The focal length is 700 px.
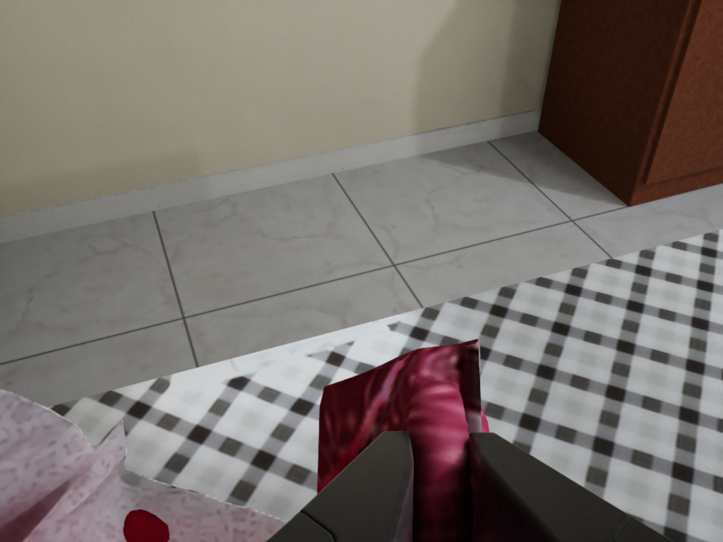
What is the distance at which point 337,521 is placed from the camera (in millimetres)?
72

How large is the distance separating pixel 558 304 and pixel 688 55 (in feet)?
4.546

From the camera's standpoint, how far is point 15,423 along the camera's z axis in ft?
0.866

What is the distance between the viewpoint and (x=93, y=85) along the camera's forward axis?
5.352 feet

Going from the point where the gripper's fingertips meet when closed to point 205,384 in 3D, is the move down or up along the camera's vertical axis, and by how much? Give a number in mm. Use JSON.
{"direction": "down", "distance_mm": 38}

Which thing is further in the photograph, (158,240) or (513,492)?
(158,240)

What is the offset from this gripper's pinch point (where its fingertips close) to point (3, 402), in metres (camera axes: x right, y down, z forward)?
(-0.146, 0.020, 0.157)

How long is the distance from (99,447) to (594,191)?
6.082ft

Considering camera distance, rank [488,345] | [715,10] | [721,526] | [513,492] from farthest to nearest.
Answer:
1. [715,10]
2. [488,345]
3. [721,526]
4. [513,492]

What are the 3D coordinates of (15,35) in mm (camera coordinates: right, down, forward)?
(-741, -505, 1508)

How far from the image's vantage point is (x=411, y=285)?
1645 millimetres

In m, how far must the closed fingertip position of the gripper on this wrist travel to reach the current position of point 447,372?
0.016

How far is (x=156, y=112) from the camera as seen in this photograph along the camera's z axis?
1.728 meters

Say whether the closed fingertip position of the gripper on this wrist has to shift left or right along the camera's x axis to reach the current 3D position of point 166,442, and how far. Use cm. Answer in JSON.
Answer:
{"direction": "left", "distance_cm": 11.9}

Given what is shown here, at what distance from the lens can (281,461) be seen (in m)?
0.382

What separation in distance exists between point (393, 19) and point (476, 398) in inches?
72.04

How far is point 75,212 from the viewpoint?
179.6 cm

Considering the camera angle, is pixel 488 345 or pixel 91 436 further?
pixel 488 345

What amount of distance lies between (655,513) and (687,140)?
5.397ft

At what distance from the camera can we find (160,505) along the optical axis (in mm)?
306

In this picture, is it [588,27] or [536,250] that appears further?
[588,27]

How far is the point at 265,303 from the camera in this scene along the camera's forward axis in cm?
159.8

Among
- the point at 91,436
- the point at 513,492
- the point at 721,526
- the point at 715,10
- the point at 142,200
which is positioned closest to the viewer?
the point at 513,492

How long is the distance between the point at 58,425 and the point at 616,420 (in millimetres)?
295

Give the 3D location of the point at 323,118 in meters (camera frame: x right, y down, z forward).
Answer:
(-0.105, -0.416, 1.914)

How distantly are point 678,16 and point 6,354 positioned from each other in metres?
1.639

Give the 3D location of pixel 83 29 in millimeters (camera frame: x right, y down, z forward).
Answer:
(-613, -532, 1552)
